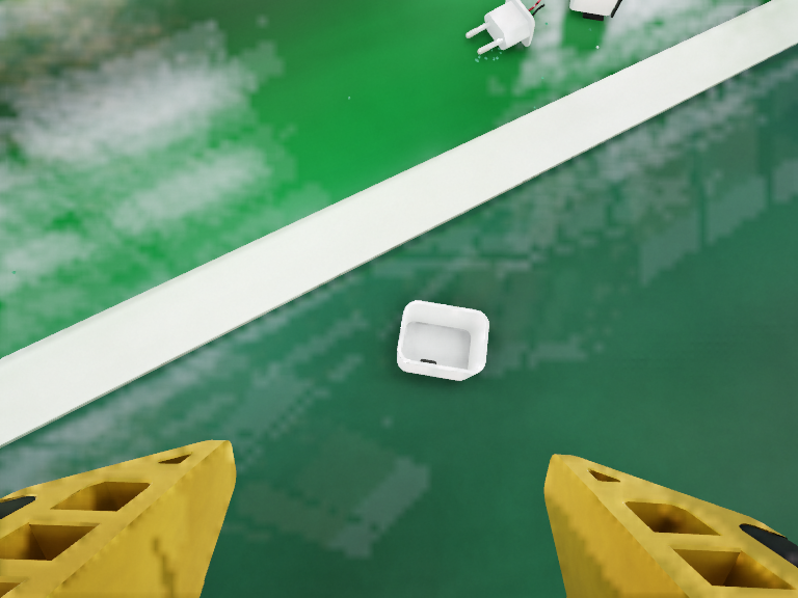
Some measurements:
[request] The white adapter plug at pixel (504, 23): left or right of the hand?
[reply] Right.
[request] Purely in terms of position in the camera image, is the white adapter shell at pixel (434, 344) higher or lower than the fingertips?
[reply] Higher.
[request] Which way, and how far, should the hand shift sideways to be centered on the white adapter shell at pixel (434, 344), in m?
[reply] Right 0.019 m.
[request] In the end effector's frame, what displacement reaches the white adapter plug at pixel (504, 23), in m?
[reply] Right 0.071 m, up 0.153 m and forward 0.247 m.
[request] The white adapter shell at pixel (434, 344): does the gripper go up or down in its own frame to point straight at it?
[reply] Down.
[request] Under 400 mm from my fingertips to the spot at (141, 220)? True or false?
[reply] True.
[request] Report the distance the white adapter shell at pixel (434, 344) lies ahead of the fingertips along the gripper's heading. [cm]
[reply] 9.8 cm.
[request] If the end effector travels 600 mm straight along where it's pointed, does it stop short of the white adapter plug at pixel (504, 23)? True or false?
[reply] False.
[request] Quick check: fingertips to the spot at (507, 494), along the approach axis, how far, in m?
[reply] 0.055 m.
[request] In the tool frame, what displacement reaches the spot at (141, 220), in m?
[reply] Left 0.155 m, up 0.032 m and forward 0.147 m.
